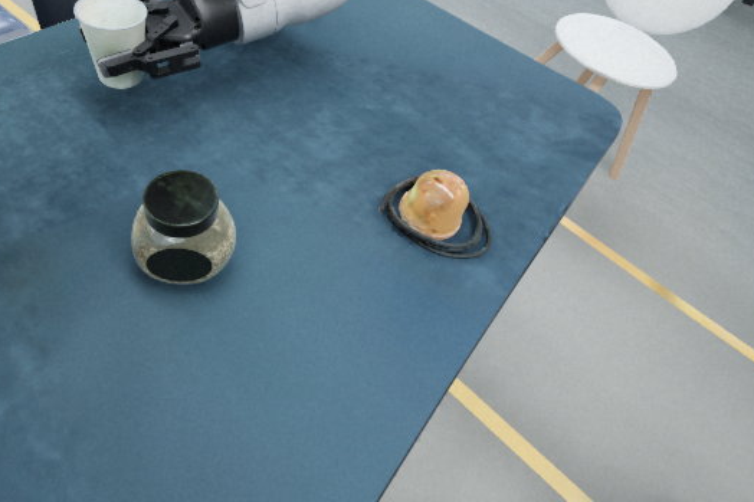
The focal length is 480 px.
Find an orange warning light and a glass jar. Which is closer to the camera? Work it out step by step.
Orange warning light: at (446, 197), depth ~ 53.4 cm
Glass jar: at (205, 248), depth ~ 42.4 cm
Depths: 42.4 < 53.4
Closer: glass jar
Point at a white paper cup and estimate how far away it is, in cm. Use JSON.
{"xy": [124, 17], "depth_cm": 55.6}
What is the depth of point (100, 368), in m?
0.41
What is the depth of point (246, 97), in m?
0.67
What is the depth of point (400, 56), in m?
0.80
